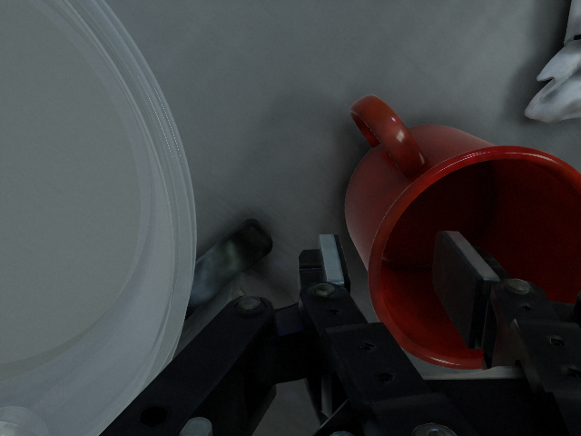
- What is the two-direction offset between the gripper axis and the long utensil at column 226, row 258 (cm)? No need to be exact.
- Aligning the claw with the long utensil at column 226, row 258 in the gripper's frame takes 6cm left and 3cm down.
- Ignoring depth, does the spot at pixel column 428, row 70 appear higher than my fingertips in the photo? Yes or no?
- Yes.
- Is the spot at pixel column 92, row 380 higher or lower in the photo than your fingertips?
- In the photo, the spot at pixel column 92, row 380 appears lower than the fingertips.
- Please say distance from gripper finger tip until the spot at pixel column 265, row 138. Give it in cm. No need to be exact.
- Looks like 10cm.
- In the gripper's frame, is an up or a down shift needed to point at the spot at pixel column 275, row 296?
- In the gripper's own frame, pointing straight at the spot at pixel column 275, row 296 requires the gripper to move down.
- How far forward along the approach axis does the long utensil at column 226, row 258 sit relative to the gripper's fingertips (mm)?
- About 70mm, forward only.
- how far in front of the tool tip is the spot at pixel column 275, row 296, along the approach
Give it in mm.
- 73mm from the fingertips.
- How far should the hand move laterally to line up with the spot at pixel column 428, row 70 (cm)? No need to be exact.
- 3cm right to line up with the spot at pixel column 428, row 70.
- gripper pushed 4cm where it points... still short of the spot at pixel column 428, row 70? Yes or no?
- Yes.
